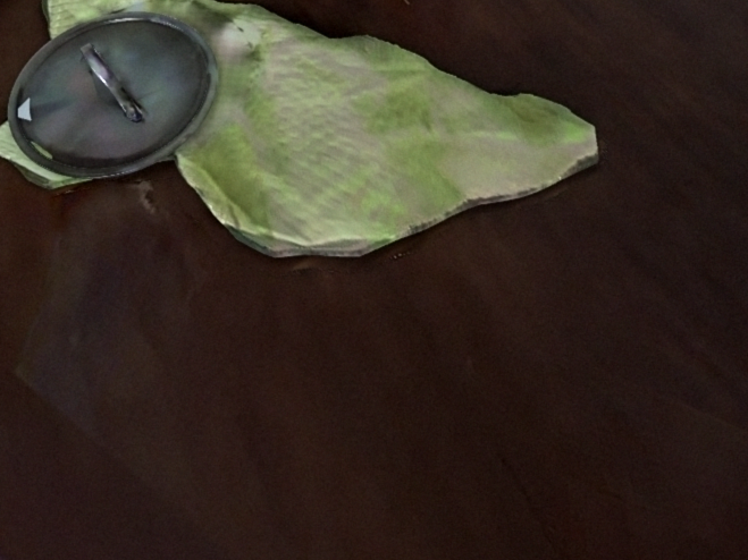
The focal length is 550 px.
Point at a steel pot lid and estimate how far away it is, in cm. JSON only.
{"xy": [111, 95], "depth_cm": 50.8}
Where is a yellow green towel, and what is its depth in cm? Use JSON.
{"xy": [316, 140], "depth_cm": 48.4}
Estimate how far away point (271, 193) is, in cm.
46.7
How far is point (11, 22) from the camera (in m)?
0.573
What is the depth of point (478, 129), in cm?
51.4
